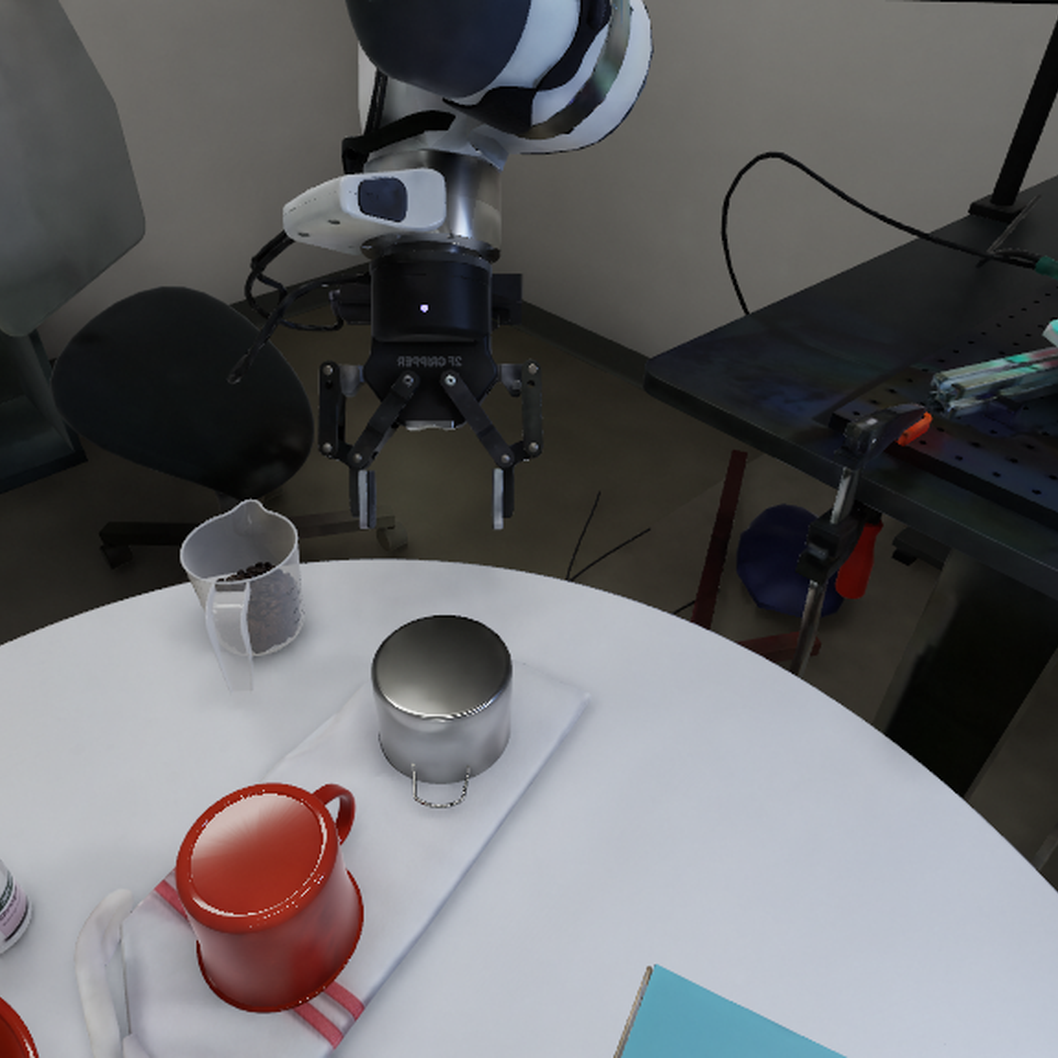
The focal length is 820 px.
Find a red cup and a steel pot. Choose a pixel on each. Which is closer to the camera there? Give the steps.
Red cup: pixel (270, 948), depth ≈ 39.4 cm
Steel pot: pixel (434, 722), depth ≈ 48.9 cm
Comparison: 39.4 < 48.9
Answer: red cup
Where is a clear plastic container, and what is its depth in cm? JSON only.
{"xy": [247, 528], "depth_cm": 63.3}
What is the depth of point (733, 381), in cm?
66.4
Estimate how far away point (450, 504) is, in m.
1.975
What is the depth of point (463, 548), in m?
1.849
